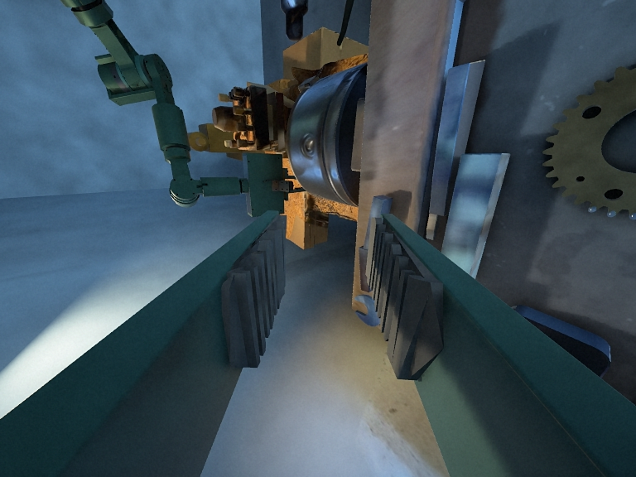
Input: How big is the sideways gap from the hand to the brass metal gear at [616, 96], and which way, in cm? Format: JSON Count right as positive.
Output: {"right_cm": 14.5}
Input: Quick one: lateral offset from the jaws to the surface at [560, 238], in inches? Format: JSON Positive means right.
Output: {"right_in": 6.0}
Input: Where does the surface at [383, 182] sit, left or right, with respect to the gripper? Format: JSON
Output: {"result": "right"}
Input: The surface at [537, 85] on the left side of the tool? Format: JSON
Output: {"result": false}
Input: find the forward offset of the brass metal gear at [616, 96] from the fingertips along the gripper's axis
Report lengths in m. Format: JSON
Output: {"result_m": 0.060}
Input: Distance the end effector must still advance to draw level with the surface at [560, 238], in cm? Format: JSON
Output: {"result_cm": 6.4}
